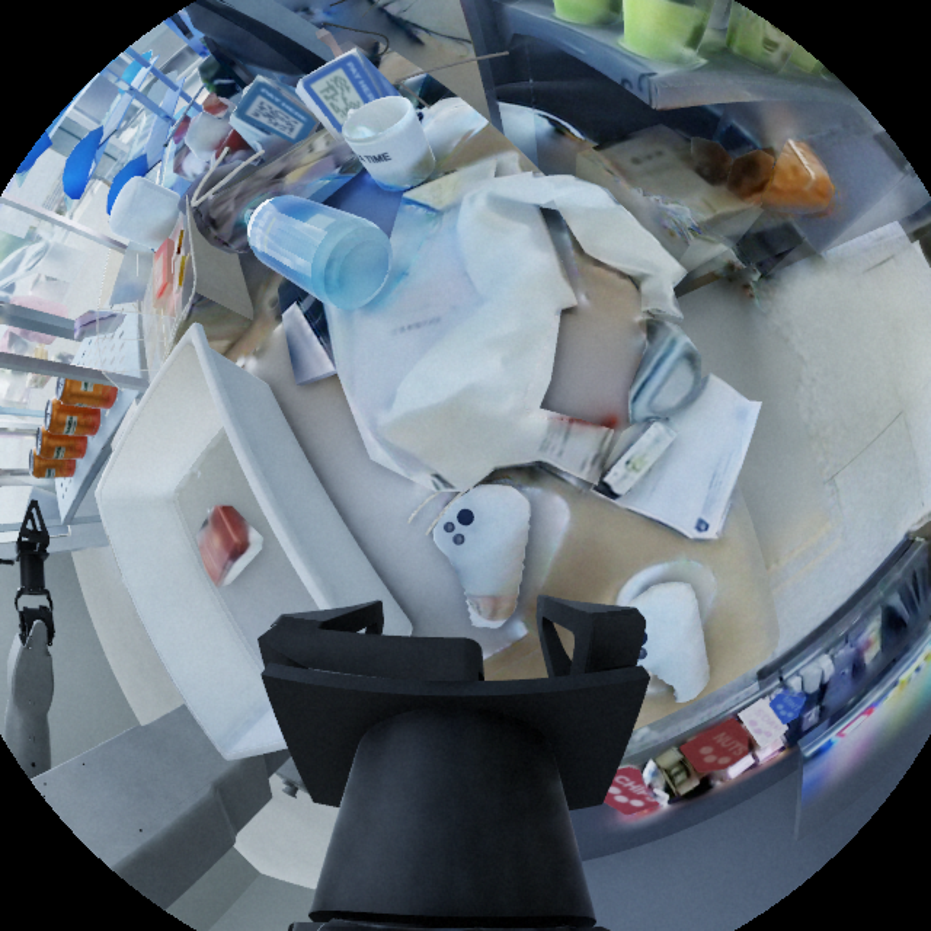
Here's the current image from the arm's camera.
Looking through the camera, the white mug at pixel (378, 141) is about 24.8 centimeters away.
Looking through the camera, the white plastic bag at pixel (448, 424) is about 29.7 centimeters away.
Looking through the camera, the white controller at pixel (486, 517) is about 28.5 centimeters away.
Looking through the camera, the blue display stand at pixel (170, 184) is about 43.3 centimeters away.
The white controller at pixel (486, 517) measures 6.8 centimeters across.
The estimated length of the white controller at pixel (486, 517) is 10.4 centimeters.
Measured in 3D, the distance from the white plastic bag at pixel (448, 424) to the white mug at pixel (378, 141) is 28.4 centimeters.
